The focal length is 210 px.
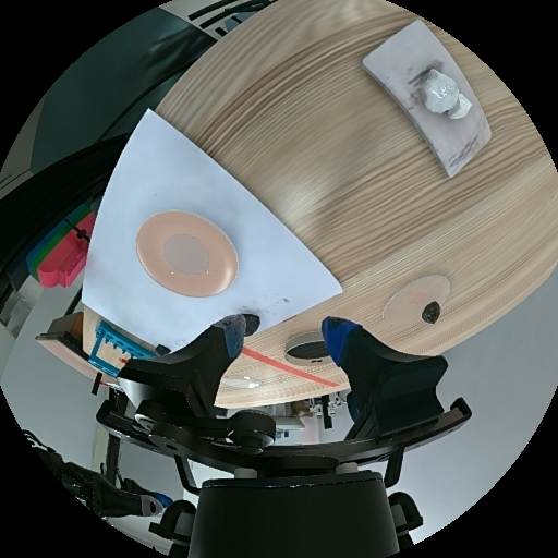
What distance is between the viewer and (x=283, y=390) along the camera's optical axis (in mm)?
458

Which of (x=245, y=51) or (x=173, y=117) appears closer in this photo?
(x=245, y=51)

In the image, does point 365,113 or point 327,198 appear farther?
point 327,198

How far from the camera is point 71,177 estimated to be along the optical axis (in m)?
0.126

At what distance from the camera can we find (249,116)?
0.290 ft

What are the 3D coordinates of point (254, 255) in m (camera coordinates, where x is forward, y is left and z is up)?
(0.158, 0.019, 0.018)

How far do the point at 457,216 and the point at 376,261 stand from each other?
0.089m

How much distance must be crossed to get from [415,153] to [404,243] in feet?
0.253

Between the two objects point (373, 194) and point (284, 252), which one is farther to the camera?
point (284, 252)

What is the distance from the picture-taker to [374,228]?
14.1 cm

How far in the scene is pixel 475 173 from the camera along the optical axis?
0.095m

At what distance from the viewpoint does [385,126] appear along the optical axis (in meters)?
0.088

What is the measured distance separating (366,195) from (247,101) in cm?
9.6

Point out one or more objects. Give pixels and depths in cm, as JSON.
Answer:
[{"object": "peach dish", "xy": [179, 235], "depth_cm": 14.2}, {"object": "blue tube rack", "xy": [105, 331], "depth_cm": 24.9}, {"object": "pinkish gray streak plate", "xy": [403, 85], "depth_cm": 6.2}, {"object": "dark mineral", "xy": [432, 310], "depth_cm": 19.5}, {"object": "white paper sheet", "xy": [149, 189], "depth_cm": 11.3}]

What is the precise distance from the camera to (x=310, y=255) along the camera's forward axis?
0.518 feet

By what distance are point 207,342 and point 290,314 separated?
0.129 meters

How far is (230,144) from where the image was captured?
0.100m

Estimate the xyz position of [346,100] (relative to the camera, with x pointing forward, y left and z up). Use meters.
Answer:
(0.080, -0.037, 0.099)
